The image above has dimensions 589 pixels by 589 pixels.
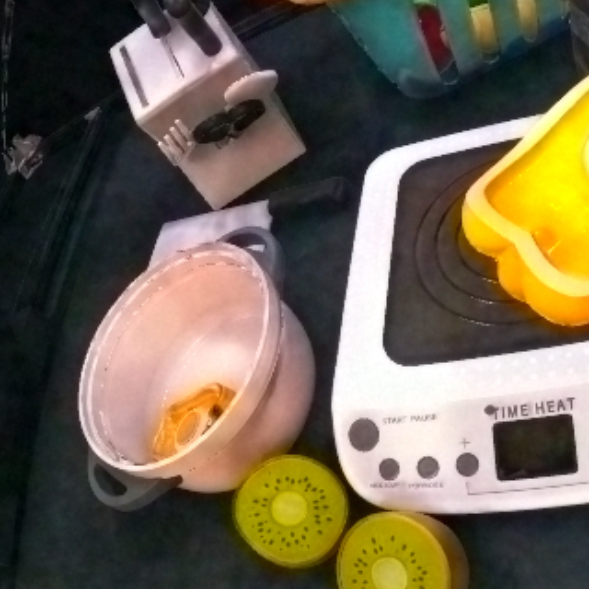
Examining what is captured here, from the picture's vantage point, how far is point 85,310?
0.418m

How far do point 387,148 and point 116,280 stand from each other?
8.87 inches

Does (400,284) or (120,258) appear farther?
(120,258)

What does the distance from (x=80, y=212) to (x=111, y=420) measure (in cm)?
31.9

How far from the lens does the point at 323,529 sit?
0.198m

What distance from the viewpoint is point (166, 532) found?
0.875 ft

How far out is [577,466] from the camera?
0.160 m

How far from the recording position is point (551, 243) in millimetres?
80

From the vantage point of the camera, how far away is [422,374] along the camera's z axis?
0.201 meters

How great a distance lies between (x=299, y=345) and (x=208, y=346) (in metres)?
0.085

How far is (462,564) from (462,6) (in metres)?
0.285

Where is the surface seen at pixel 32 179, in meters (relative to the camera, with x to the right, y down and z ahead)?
(-0.355, -0.137, 0.683)

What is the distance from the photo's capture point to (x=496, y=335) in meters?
0.193

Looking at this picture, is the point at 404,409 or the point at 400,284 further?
the point at 400,284

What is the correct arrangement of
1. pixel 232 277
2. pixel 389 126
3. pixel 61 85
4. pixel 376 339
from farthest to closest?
pixel 61 85
pixel 389 126
pixel 232 277
pixel 376 339

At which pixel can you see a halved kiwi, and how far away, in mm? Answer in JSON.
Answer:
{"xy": [280, 516], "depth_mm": 203}

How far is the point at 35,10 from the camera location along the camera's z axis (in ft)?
1.820

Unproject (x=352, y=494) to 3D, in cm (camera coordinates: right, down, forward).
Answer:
(2.1, 8.5, 22.7)
